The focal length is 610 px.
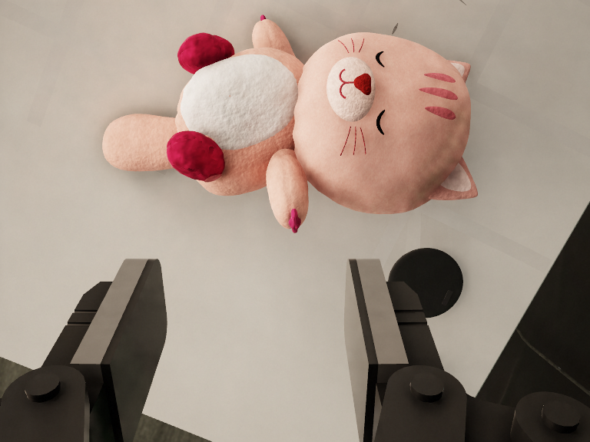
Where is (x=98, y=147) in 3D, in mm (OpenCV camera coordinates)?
(-148, -55, 458)

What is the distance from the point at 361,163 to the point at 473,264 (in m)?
0.17

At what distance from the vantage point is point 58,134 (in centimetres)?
45.6

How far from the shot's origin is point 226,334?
19.39 inches

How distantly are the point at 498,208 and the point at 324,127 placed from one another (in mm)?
178

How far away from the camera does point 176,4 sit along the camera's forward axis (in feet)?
1.41

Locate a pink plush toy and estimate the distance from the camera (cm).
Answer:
(264, 107), 36.4 cm

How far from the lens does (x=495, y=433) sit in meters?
0.09

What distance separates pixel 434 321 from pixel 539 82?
19.5 cm

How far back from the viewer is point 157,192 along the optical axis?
46.4cm

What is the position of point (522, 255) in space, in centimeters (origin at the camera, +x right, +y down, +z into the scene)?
(17.4, 2.7, 46.5)

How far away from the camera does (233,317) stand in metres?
0.49

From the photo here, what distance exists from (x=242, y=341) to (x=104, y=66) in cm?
23.7

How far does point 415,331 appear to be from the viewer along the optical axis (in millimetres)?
114

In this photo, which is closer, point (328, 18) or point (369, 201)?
point (369, 201)

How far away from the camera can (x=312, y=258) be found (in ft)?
1.55

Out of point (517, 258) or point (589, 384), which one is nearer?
point (517, 258)

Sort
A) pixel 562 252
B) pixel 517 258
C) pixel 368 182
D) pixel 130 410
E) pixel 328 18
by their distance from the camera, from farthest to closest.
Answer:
pixel 562 252 → pixel 517 258 → pixel 328 18 → pixel 368 182 → pixel 130 410
